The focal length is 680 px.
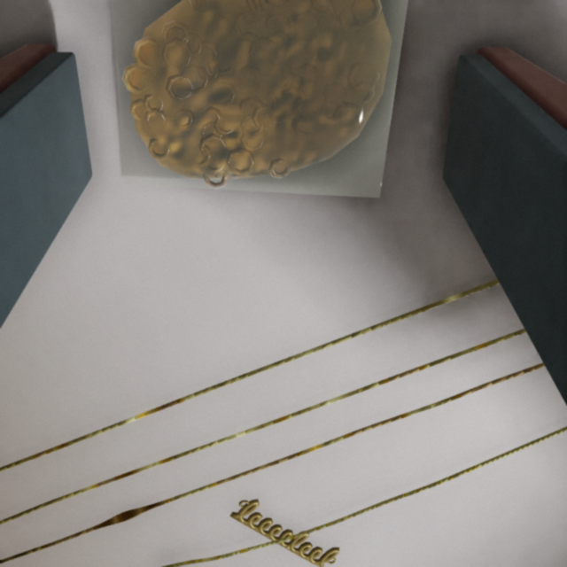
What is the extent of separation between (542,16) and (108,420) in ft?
0.371

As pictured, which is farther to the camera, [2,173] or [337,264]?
[337,264]

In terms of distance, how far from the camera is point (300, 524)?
6.50 inches

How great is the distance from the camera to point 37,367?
140 millimetres

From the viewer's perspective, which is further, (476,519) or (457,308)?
(476,519)

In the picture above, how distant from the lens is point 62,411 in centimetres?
14.6

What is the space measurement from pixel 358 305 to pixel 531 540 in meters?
0.084

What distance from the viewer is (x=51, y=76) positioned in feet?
0.291

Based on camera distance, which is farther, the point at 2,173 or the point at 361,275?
the point at 361,275

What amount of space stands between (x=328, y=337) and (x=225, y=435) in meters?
0.034

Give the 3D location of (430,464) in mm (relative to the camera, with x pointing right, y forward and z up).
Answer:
(33, 155, -41)

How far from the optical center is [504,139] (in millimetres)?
79

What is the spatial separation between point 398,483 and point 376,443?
14mm

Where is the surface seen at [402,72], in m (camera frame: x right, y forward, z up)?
(0.019, 0.110, 0.034)

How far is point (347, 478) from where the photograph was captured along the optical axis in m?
0.157

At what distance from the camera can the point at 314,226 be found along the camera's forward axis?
124mm

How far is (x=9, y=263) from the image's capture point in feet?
0.244
